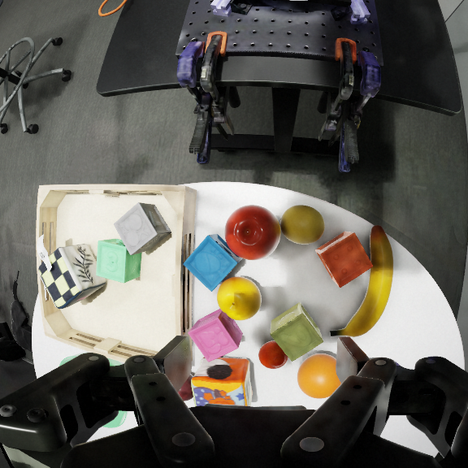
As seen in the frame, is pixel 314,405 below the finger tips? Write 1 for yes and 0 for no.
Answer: 1
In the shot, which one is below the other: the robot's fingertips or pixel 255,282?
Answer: the robot's fingertips
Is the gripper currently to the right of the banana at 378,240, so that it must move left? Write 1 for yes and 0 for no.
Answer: 0
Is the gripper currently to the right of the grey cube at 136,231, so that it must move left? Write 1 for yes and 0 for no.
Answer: 1
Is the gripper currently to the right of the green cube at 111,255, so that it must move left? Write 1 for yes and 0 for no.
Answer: 1
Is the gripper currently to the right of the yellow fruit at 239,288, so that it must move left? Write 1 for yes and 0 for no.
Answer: 1
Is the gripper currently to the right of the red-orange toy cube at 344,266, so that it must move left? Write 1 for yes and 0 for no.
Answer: 0
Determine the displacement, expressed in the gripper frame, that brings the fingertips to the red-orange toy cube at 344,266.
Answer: 10.1 centimetres to the right, 3.2 centimetres up, 20.5 centimetres forward
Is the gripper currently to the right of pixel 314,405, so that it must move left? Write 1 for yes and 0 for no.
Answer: 0
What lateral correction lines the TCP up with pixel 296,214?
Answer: 3.7 centimetres to the right
